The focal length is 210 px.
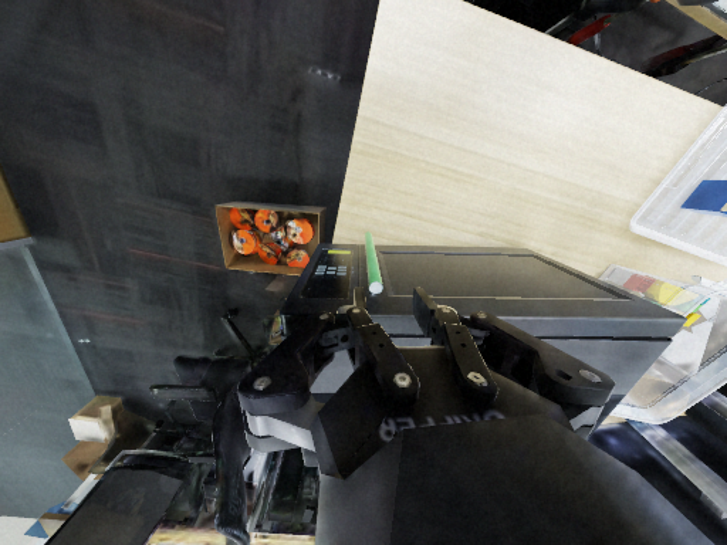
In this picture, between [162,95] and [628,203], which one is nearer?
[628,203]

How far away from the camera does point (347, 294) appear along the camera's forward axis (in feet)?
0.825

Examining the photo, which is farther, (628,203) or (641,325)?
(628,203)

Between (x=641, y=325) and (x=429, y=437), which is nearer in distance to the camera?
(x=429, y=437)

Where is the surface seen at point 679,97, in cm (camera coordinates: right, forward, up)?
(51.8, 34.5, 28.7)

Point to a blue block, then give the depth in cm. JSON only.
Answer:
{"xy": [713, 200], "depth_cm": 37.6}

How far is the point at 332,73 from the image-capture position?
1.004 m

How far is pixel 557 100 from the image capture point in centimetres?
34.4

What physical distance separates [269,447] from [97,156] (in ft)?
6.109

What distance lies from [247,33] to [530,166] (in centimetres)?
131.9

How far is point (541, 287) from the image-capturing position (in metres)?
0.282

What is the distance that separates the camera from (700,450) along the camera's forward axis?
69.2 cm

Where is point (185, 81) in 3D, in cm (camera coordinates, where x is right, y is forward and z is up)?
(-84.8, 100.1, 90.8)

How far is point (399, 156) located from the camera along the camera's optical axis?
37.5cm

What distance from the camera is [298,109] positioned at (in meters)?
1.060

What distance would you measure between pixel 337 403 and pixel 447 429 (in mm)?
41

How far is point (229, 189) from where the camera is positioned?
1.207 m

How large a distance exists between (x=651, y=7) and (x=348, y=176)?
67.94 inches
